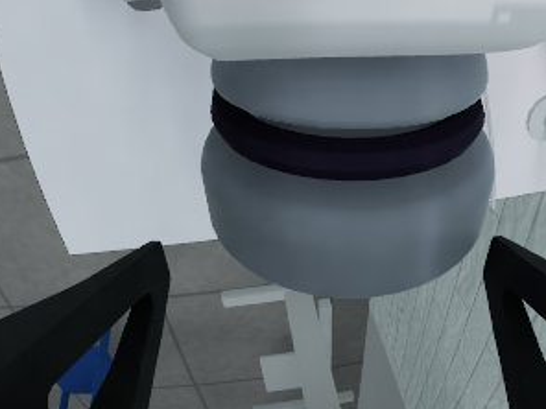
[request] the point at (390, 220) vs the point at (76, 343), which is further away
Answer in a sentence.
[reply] Of the pair the point at (390, 220) and the point at (76, 343), the one farther out is the point at (390, 220).
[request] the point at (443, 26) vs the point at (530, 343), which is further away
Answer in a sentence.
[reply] Of the pair the point at (443, 26) and the point at (530, 343), the one farther out is the point at (530, 343).
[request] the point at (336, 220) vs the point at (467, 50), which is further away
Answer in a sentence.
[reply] Of the pair the point at (336, 220) and the point at (467, 50), the one farther out is the point at (336, 220).
